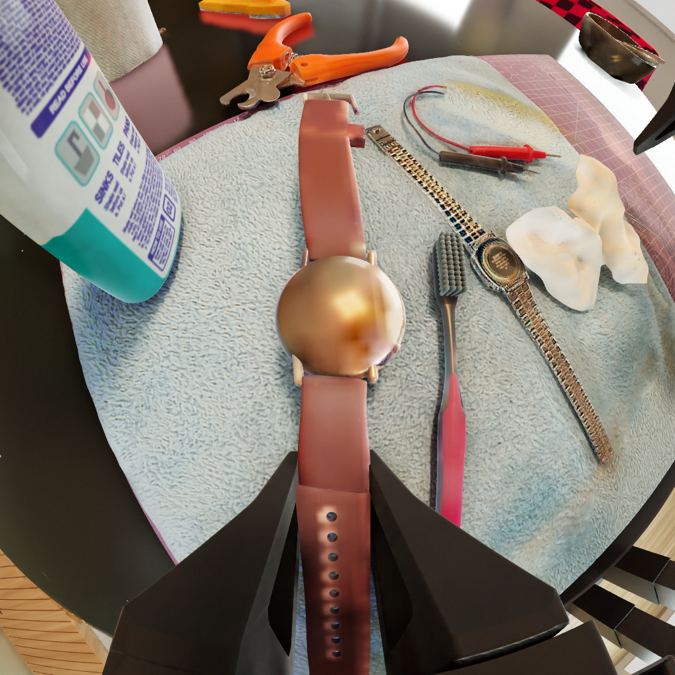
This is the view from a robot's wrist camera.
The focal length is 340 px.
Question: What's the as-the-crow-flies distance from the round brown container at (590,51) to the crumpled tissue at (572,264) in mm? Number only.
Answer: 368

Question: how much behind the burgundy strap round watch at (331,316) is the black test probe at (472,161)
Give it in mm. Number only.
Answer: 51

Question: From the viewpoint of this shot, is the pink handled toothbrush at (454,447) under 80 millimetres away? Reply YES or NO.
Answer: NO

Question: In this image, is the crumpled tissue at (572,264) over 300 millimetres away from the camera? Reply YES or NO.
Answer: NO

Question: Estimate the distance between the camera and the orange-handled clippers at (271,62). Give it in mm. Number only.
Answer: 165

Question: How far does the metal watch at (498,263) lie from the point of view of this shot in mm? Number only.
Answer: 136

